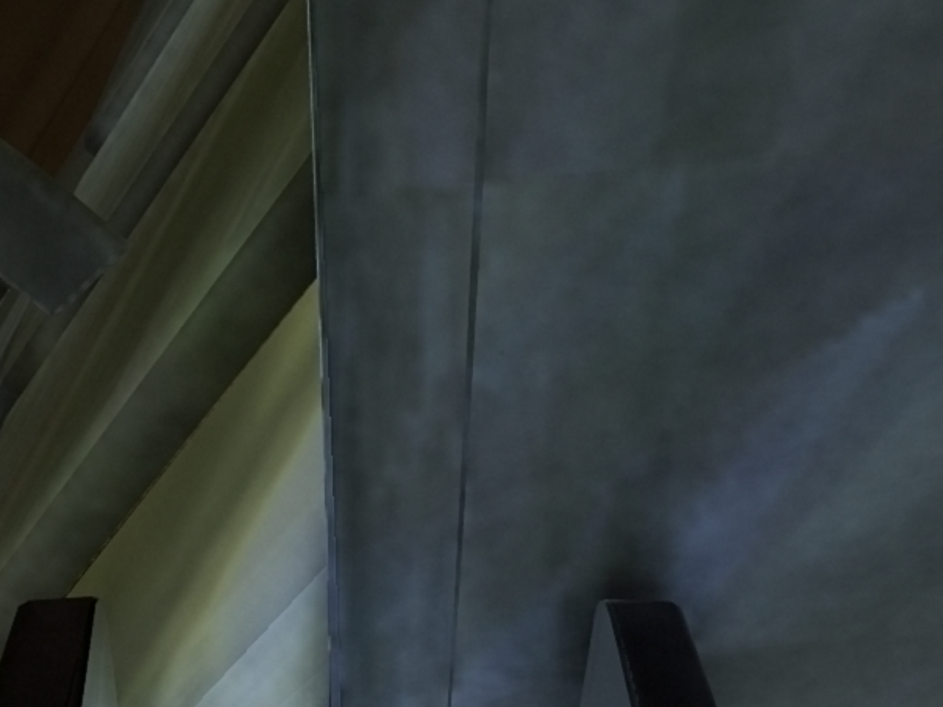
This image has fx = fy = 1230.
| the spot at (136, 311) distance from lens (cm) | 26 |
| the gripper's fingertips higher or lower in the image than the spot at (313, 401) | lower |
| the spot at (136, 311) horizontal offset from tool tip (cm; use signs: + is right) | -4 |
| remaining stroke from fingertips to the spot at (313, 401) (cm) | 3 |
